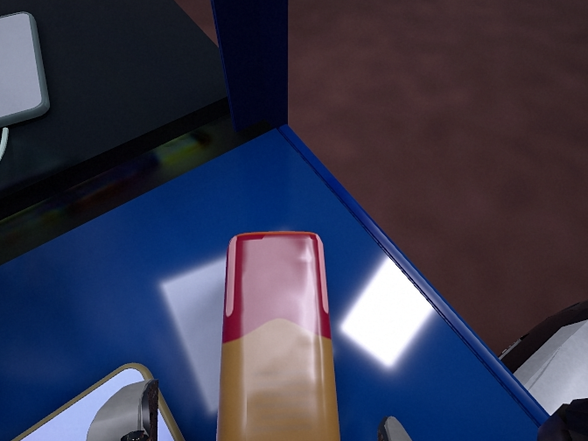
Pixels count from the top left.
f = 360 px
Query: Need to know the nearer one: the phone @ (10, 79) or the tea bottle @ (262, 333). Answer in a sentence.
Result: The closer one is the tea bottle.
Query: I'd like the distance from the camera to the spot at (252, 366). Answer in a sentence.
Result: Its depth is about 15.8 cm.
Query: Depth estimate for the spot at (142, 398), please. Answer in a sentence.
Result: Its depth is about 13.3 cm.
